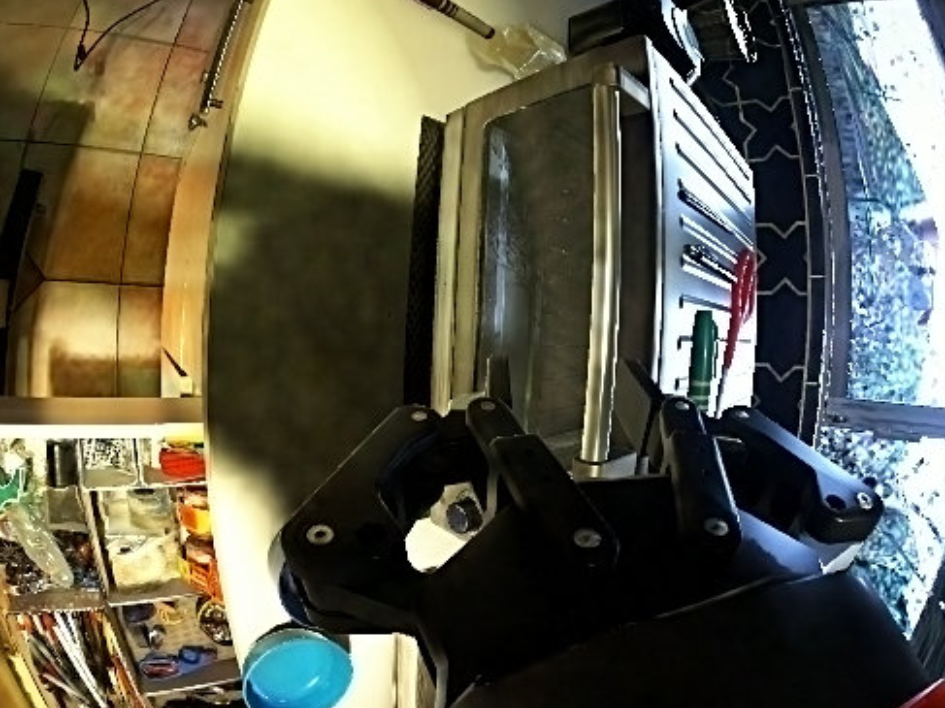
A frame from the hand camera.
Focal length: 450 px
The blue bowl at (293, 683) lies ahead of the gripper tips, along the gripper axis, by 0.04 meters.
To be in line with the surface at (385, 332), the fingertips should slide 0.12 meters to the left.
The TCP must translate sideways to align with the blue bowl, by 0.22 meters to the left.
The lateral move that lines the hand up with the surface at (338, 224) is 0.16 meters to the left.
The side of the gripper that the surface at (266, 191) is on is the left.
The forward distance from the fingertips along the gripper's axis to the surface at (385, 332) is 0.24 meters.
